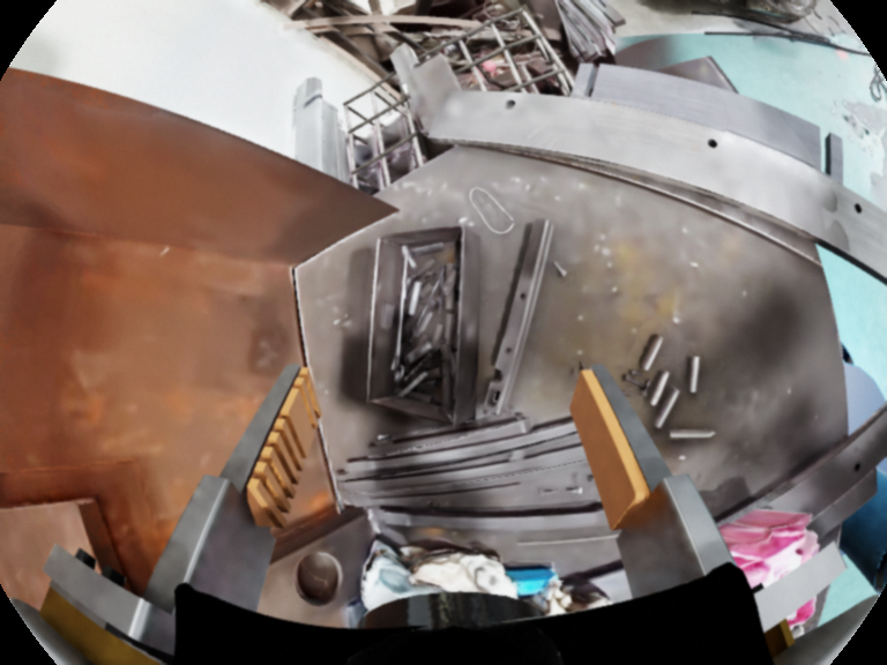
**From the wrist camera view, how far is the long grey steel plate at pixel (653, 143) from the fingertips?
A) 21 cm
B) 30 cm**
B

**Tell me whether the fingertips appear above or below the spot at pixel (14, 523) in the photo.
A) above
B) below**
A

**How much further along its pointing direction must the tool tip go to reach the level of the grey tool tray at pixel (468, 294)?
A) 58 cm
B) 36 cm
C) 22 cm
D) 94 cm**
C

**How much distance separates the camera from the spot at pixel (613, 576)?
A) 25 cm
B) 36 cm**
A

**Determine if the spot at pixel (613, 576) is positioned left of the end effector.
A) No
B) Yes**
A

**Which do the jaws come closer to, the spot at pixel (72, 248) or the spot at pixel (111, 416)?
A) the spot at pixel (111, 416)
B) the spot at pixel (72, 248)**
A

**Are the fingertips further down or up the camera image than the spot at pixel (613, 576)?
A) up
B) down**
A

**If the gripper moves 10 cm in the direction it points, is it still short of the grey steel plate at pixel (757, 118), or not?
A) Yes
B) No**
A

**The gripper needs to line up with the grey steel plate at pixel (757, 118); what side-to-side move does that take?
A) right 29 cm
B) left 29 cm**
A

